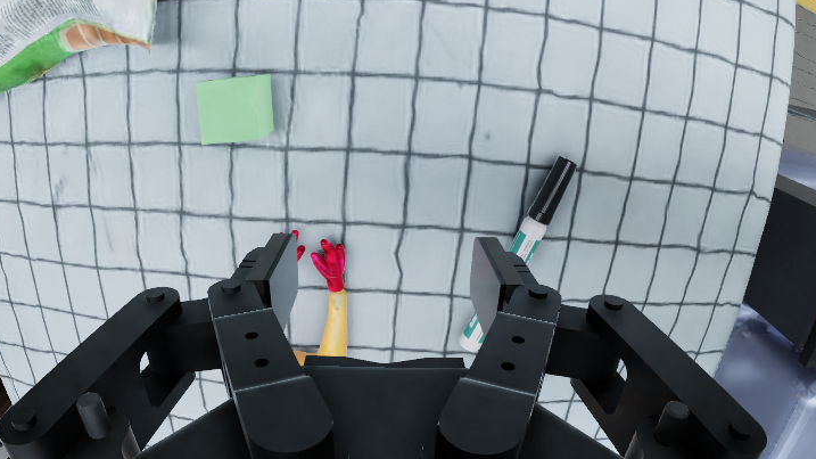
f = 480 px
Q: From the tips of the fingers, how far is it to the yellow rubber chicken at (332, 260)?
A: 6.1 in.
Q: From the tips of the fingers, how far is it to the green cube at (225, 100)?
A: 5.9 in.
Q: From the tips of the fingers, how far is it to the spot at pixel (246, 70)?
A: 7.2 in.
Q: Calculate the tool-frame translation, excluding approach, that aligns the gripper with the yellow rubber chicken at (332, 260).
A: Left 1.3 in, then down 2.4 in.
